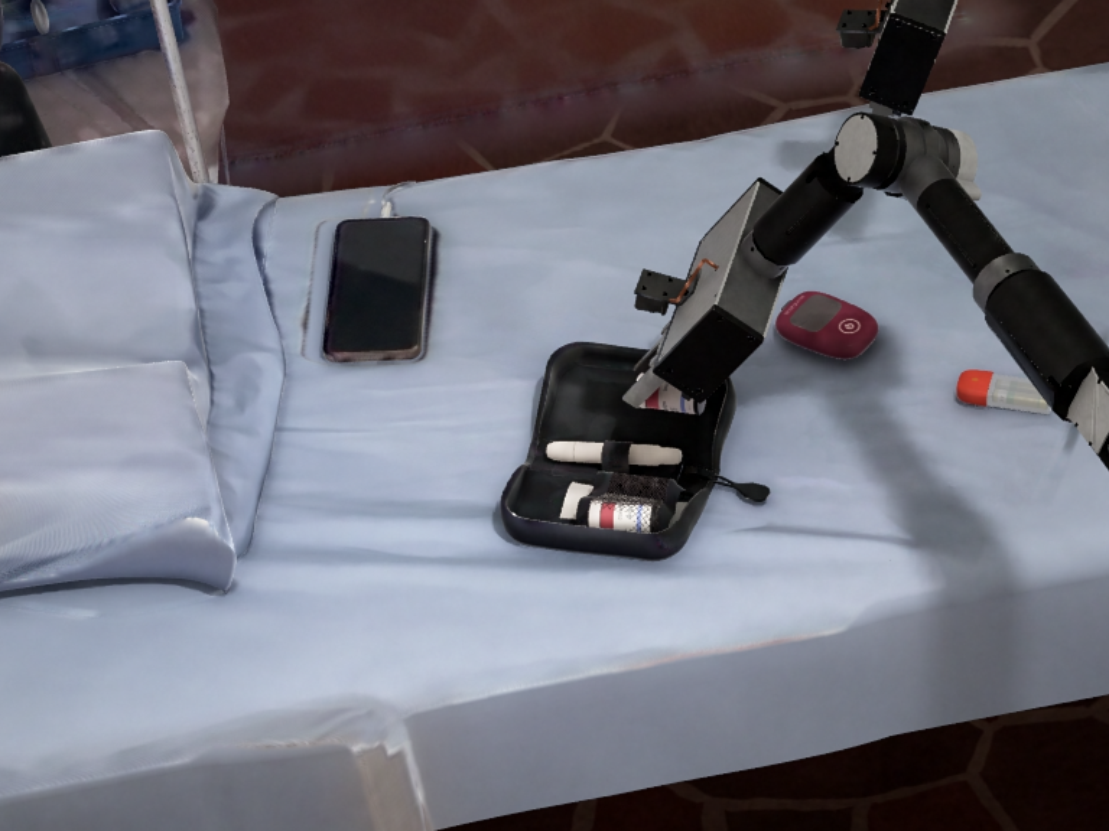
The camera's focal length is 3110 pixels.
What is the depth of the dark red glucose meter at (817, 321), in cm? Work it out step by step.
Actual size ≈ 8.0 cm
Edge pixels: (782, 306), (870, 344)
Size in pixels = sqrt((870 - 782)^2 + (344 - 306)^2) = 96 px
Depth = focal length * actual size / size in pixels = 3110 * 8.0 / 96 = 259.2 cm
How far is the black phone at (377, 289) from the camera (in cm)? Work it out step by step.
Actual size ≈ 8.3 cm
Edge pixels: (329, 286), (425, 293)
Size in pixels = sqrt((425 - 329)^2 + (293 - 286)^2) = 96 px
Depth = focal length * actual size / size in pixels = 3110 * 8.3 / 96 = 268.9 cm
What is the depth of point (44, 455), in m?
2.290
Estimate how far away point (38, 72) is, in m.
3.405
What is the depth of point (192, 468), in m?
2.285
